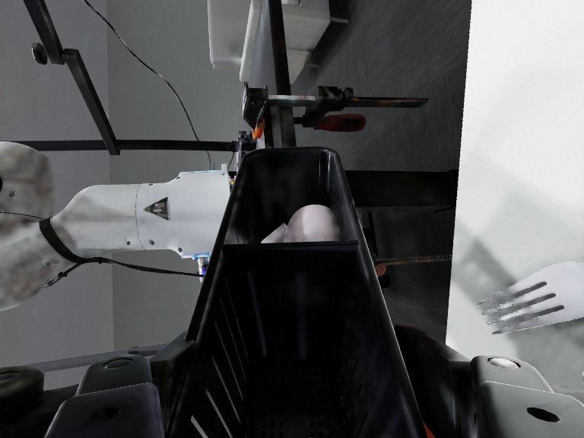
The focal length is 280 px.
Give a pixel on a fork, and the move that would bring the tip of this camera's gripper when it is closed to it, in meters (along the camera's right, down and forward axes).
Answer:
(570,272), offset (0.131, -0.023, 0.029)

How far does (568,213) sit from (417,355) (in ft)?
0.402

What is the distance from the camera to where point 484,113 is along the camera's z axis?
0.182 meters

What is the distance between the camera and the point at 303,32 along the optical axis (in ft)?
5.380

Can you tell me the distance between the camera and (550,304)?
5.59 inches

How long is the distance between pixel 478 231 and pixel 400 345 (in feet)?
0.432

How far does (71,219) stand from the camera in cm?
40.4

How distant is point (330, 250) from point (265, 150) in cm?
9.9

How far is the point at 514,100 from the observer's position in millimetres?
163

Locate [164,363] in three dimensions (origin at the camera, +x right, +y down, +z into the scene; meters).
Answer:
(-0.030, 0.034, 0.067)

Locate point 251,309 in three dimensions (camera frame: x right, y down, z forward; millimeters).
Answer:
(-20, 45, 141)

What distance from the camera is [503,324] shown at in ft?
0.572

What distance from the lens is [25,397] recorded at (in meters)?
0.051

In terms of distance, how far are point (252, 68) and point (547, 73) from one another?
1.662ft

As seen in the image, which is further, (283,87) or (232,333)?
(283,87)

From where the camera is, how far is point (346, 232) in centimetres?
13.9

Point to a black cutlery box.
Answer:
(249, 316)

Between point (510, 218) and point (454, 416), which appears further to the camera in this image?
point (510, 218)

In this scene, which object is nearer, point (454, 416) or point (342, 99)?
point (454, 416)
